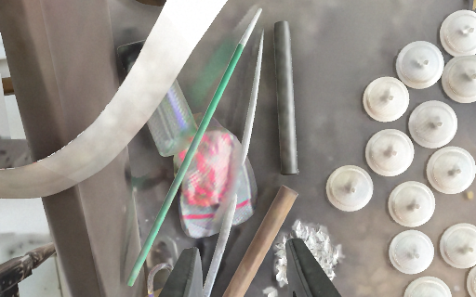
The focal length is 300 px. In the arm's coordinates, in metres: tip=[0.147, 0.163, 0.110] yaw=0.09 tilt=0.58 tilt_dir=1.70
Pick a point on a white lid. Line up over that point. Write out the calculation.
White lid: pixel (402, 253)
Going straight down, the gripper lands at: (241, 203)
Gap right in the image ≈ 0.095 m
Gap up in the image ≈ -0.037 m
Image right, in the arm's axes = (cos(yaw), sin(yaw)) = (cos(0.09), sin(0.09)) = (0.996, 0.090)
Image up, in the arm's axes = (-sin(yaw), cos(yaw)) = (-0.090, 0.996)
Move = gap right × image right + gap up × image up = 0.095 × (0.996, 0.090) + (-0.037) × (-0.090, 0.996) = (0.098, -0.028) m
New position = tip + move = (0.147, 0.163) + (0.098, -0.028) = (0.245, 0.135) m
Length of the move = √(0.098² + (-0.028)²) = 0.102 m
Already lined up (within 0.02 m)? 0.102 ≥ 0.02, so no
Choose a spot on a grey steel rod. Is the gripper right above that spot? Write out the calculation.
Grey steel rod: pixel (288, 153)
Going straight down, the gripper lands at: (241, 203)
Gap right in the image ≈ 0.030 m
Gap up in the image ≈ 0.028 m
Image right, in the arm's axes = (cos(yaw), sin(yaw)) = (cos(0.09), sin(0.09)) = (0.996, 0.090)
Image up, in the arm's axes = (-sin(yaw), cos(yaw)) = (-0.090, 0.996)
Move = gap right × image right + gap up × image up = 0.030 × (0.996, 0.090) + 0.028 × (-0.090, 0.996) = (0.027, 0.031) m
New position = tip + move = (0.147, 0.163) + (0.027, 0.031) = (0.174, 0.194) m
Length of the move = √(0.027² + 0.031²) = 0.041 m
Lined up (within 0.02 m)? 0.041 ≥ 0.02, so no
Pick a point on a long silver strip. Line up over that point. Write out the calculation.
Long silver strip: pixel (158, 58)
Going straight down, the gripper lands at: (241, 203)
Gap right in the image ≈ -0.030 m
Gap up in the image ≈ 0.075 m
Image right, in the arm's axes = (cos(yaw), sin(yaw)) = (cos(0.09), sin(0.09)) = (0.996, 0.090)
Image up, in the arm's axes = (-sin(yaw), cos(yaw)) = (-0.090, 0.996)
Move = gap right × image right + gap up × image up = -0.030 × (0.996, 0.090) + 0.075 × (-0.090, 0.996) = (-0.037, 0.072) m
New position = tip + move = (0.147, 0.163) + (-0.037, 0.072) = (0.110, 0.235) m
Length of the move = √((-0.037)² + 0.072²) = 0.081 m
Already lined up (within 0.02 m)? 0.081 ≥ 0.02, so no
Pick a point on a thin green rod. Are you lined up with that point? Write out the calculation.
Thin green rod: pixel (224, 82)
Going straight down, the gripper lands at: (241, 203)
Gap right in the image ≈ -0.005 m
Gap up in the image ≈ 0.070 m
Image right, in the arm's axes = (cos(yaw), sin(yaw)) = (cos(0.09), sin(0.09)) = (0.996, 0.090)
Image up, in the arm's axes = (-sin(yaw), cos(yaw)) = (-0.090, 0.996)
Move = gap right × image right + gap up × image up = -0.005 × (0.996, 0.090) + 0.070 × (-0.090, 0.996) = (-0.011, 0.069) m
New position = tip + move = (0.147, 0.163) + (-0.011, 0.069) = (0.136, 0.232) m
Length of the move = √((-0.011)² + 0.069²) = 0.070 m
Lined up (within 0.02 m)? 0.070 ≥ 0.02, so no
